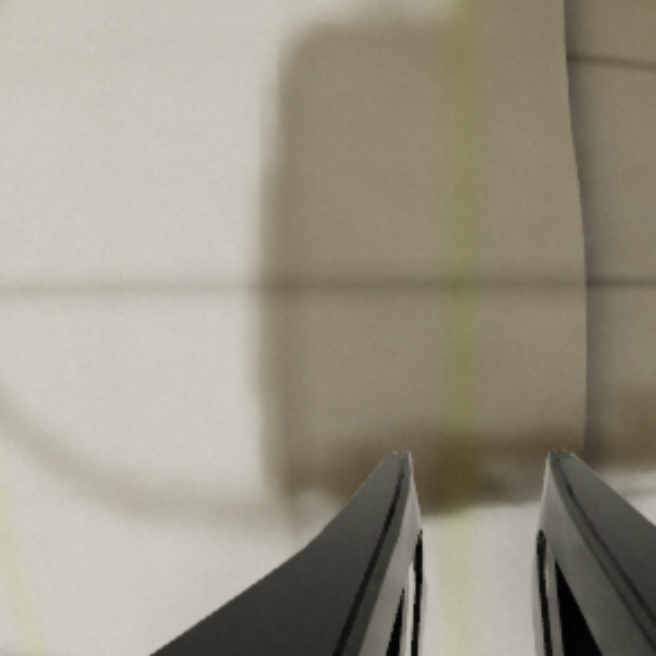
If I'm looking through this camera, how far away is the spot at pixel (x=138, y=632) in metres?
Depth: 0.117 meters.
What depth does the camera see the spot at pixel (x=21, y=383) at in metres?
About 0.113 meters from the camera.
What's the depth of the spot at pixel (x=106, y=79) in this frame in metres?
Estimated at 0.103 meters.
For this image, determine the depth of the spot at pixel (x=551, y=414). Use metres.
Maybe 0.102 meters.
